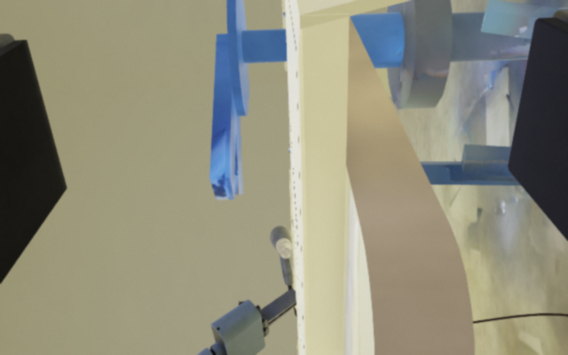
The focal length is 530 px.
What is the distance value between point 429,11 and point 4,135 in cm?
86.3

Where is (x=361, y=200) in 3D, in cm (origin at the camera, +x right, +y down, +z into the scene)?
(1.9, 0.5, 12.8)

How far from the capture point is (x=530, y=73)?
0.09 metres

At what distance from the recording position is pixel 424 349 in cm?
10.5

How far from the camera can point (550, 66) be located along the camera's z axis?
8.2 centimetres

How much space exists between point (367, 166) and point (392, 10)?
0.96 metres

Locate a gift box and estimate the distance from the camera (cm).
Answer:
(308, 84), 12.2 cm

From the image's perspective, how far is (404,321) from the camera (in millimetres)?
106

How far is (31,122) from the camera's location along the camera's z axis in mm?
87

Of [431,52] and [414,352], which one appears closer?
[414,352]

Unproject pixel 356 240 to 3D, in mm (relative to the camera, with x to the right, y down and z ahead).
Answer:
(17, 15, 127)

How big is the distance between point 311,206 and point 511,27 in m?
0.78

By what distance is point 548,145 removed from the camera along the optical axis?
0.08 meters

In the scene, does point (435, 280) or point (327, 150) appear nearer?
point (435, 280)

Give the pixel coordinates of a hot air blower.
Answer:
(284, 245)

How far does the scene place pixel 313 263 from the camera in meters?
0.15

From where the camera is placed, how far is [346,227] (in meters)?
0.15

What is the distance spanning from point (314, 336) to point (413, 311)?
63 mm

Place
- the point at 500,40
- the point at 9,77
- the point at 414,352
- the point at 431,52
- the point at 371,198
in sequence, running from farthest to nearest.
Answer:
1. the point at 500,40
2. the point at 431,52
3. the point at 371,198
4. the point at 414,352
5. the point at 9,77
